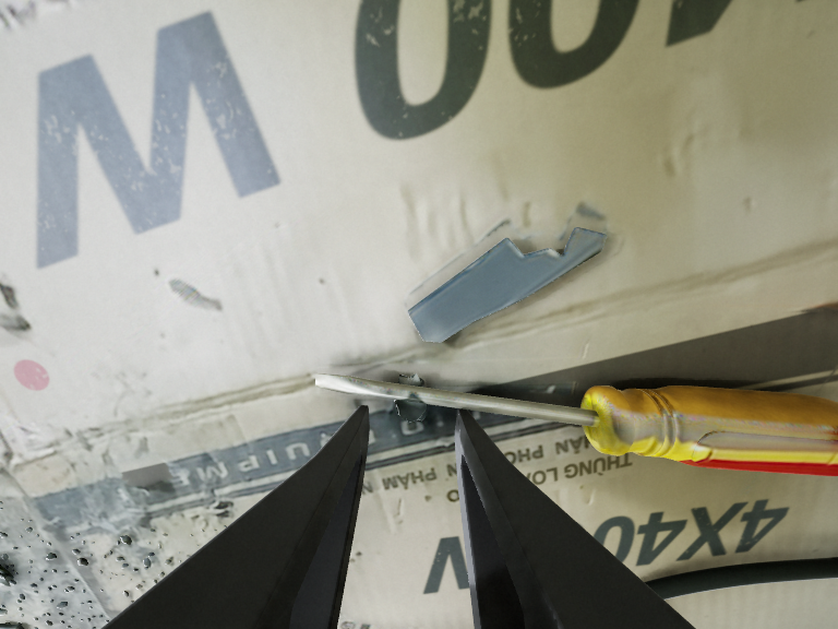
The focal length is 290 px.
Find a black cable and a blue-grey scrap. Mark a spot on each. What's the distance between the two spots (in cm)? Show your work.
Black cable: pixel (819, 568), depth ≈ 12.1 cm
Blue-grey scrap: pixel (493, 269), depth ≈ 9.5 cm
Offset across the image ≈ 19.0 cm
Depth offset = 12.1 − 9.5 = 2.6 cm
Total distance = √(offset across the image² + depth offset²) = √(19.0² + 2.6²) = 19.2 cm
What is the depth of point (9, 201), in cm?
9.3
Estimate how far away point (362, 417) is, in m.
0.092
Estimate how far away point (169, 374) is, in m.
0.108
